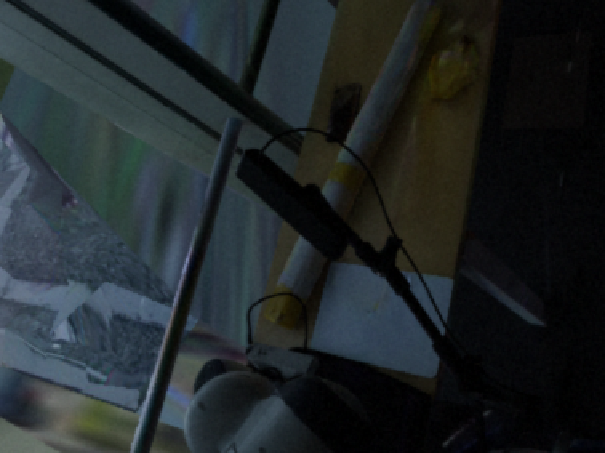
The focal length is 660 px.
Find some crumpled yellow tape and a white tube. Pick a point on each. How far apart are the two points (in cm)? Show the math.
Crumpled yellow tape: pixel (452, 76), depth ≈ 151.0 cm
White tube: pixel (404, 64), depth ≈ 155.0 cm
Gap across the image ≈ 10.8 cm
Depth gap = 155.0 - 151.0 = 4.0 cm
Distance = sqrt(gap across the image^2 + depth gap^2) = sqrt(10.8^2 + 4.0^2) = 11.5 cm
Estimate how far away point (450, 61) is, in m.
1.52
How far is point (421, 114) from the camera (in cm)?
153.6
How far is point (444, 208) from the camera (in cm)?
140.8
